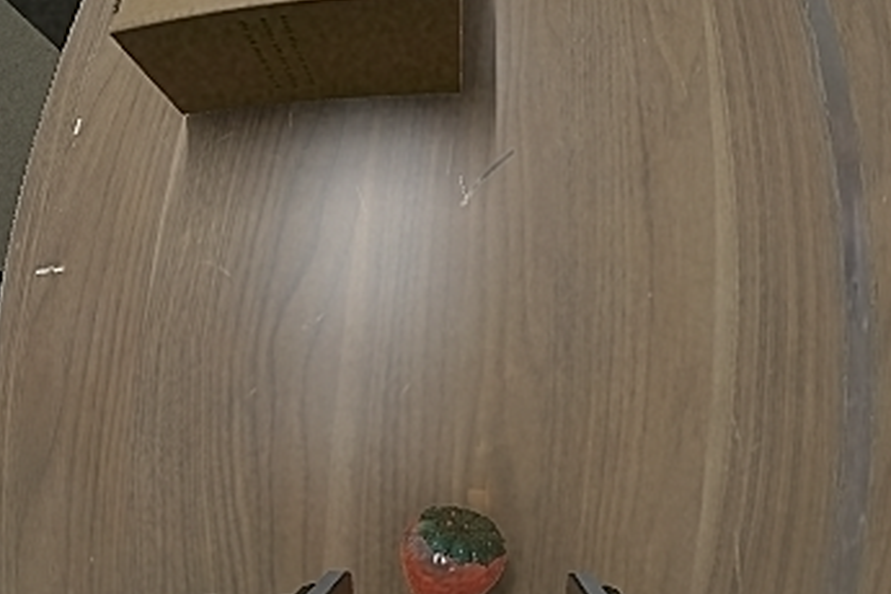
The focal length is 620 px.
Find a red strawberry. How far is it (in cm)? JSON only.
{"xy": [453, 556], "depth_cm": 22.5}
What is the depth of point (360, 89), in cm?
28.2
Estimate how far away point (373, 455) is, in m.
0.273
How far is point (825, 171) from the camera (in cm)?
29.1
